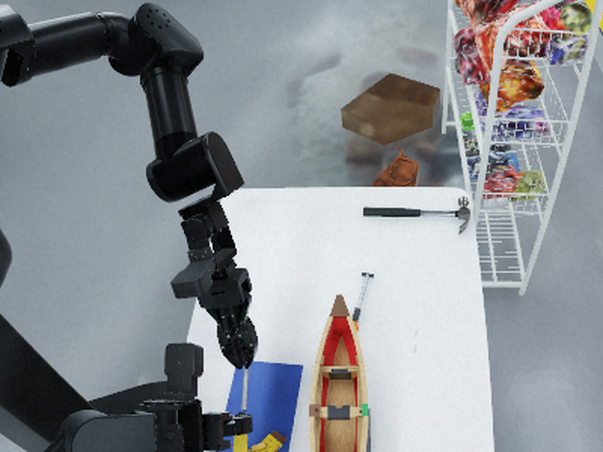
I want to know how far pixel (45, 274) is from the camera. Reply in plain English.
From the lens, pixel (45, 274) is about 2.26 m away.

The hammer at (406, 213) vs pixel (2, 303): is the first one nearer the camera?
yep

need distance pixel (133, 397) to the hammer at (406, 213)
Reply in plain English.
The straight-line distance between pixel (133, 397) and the hammer at (406, 213) is 0.95 m.

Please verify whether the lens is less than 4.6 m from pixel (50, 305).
yep

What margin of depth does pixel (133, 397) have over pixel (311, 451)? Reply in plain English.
Measured from the camera, pixel (133, 397) sits behind pixel (311, 451) by 0.74 m.

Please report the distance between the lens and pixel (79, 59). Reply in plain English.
In camera coordinates, pixel (79, 59) has a depth of 0.81 m.

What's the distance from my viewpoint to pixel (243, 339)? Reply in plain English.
The photo places pixel (243, 339) at a depth of 0.91 m.

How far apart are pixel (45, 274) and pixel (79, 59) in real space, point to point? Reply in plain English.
The distance separating pixel (45, 274) and pixel (79, 59) is roughly 1.71 m.

